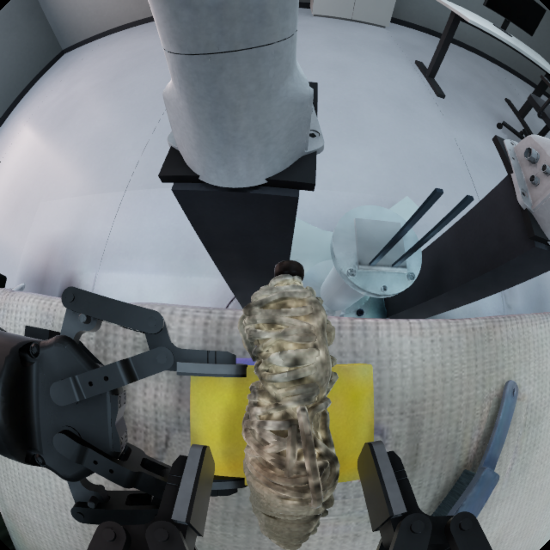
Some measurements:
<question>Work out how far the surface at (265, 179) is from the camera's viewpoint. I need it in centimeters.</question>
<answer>Approx. 25.3 centimeters</answer>
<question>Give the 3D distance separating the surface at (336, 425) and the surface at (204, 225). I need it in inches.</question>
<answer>Approx. 11.6 inches</answer>
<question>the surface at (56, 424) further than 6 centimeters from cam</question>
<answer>Yes</answer>
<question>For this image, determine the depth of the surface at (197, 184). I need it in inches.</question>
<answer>Approx. 10.5 inches</answer>
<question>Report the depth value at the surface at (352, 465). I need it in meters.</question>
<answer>Approx. 0.113 meters</answer>
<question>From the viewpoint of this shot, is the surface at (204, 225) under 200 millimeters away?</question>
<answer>No</answer>
